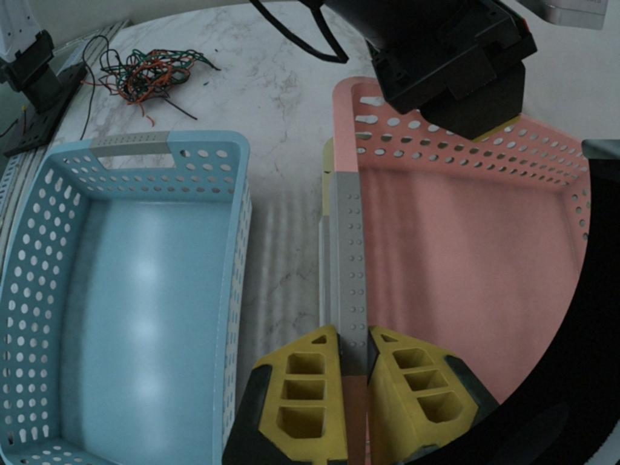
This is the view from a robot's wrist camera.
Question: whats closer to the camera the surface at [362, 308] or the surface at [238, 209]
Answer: The nearer one is the surface at [362, 308].

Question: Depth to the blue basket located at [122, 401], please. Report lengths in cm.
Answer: Looks like 17.3 cm.

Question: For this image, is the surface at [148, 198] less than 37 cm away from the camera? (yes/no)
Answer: yes

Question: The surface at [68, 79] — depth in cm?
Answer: Roughly 30.2 cm from the viewpoint.

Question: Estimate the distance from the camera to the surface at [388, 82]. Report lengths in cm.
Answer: Around 10.0 cm.

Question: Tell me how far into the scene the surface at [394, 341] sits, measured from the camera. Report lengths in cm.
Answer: Depth: 9.1 cm.

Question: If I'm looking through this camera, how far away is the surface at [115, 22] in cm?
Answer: Somewhere near 41.3 cm.

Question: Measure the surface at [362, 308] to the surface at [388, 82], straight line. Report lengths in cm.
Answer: It's about 9.1 cm.

